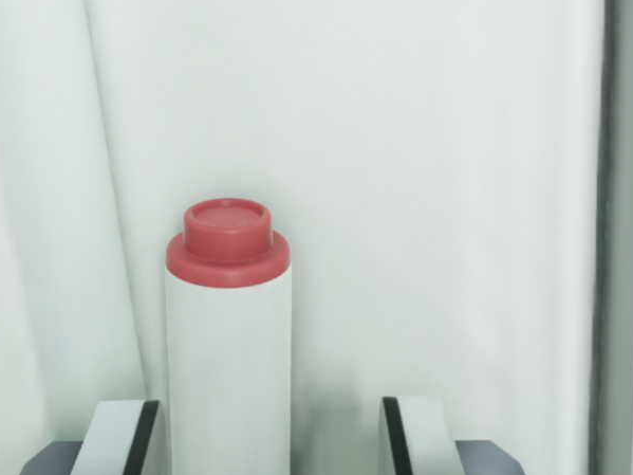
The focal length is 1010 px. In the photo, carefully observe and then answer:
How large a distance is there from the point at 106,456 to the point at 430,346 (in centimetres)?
5.8

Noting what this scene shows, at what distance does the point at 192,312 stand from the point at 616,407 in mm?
55

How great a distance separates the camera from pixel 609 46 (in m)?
0.12

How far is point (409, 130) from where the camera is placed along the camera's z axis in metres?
0.13

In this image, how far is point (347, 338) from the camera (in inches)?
5.63

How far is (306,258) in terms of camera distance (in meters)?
0.14

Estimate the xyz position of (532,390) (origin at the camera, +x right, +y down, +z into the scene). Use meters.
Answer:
(0.029, 0.021, 0.136)

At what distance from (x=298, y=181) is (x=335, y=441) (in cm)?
4.1

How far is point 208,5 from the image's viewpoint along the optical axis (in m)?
0.13

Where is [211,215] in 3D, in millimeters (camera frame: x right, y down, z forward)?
(-14, -3, 132)

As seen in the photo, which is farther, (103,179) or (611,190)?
(103,179)

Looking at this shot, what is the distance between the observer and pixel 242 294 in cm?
12.6

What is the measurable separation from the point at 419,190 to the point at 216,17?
0.04 meters

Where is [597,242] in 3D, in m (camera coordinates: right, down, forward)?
(0.035, 0.001, 0.125)

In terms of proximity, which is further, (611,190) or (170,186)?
(170,186)

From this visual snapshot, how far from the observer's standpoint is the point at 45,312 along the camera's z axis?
0.13m

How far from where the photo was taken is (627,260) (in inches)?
4.67

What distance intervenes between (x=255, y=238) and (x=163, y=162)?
24 millimetres

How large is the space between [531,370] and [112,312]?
61 millimetres

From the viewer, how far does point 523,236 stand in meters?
0.13
